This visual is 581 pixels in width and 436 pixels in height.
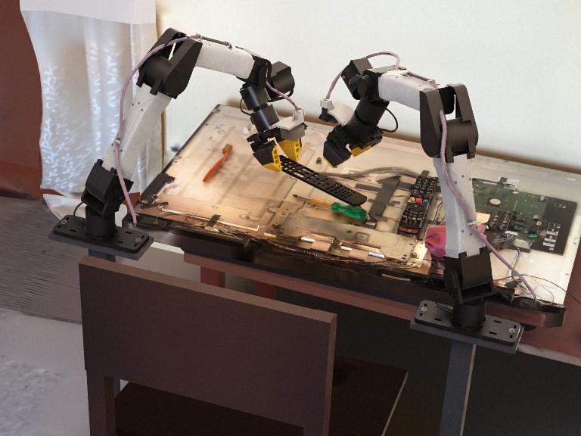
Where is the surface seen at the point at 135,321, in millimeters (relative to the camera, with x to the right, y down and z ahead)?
(-263, 176, 2149)

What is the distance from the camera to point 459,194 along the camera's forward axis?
7.814ft

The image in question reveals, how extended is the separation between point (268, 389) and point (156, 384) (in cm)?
21.2

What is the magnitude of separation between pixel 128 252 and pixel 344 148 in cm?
50.6

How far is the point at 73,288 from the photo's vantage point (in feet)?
11.49

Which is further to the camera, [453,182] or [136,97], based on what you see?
[136,97]

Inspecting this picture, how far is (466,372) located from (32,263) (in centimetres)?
154.2

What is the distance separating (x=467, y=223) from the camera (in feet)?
7.83

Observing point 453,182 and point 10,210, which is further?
point 10,210

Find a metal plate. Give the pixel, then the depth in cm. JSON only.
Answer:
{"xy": [333, 228], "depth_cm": 277.0}

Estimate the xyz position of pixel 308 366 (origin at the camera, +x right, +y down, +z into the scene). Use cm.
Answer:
(2.9, 24.4, 207.2)

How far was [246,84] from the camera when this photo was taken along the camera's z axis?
2829mm

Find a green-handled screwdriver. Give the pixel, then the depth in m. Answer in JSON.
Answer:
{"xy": [334, 207], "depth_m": 2.835}

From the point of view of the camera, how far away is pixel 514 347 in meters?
2.42

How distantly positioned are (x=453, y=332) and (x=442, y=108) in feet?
1.44

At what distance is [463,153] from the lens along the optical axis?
239.3 cm

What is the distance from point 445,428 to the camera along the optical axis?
2599 mm

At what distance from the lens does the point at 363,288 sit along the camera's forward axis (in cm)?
272.6

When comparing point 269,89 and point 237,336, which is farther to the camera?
point 269,89
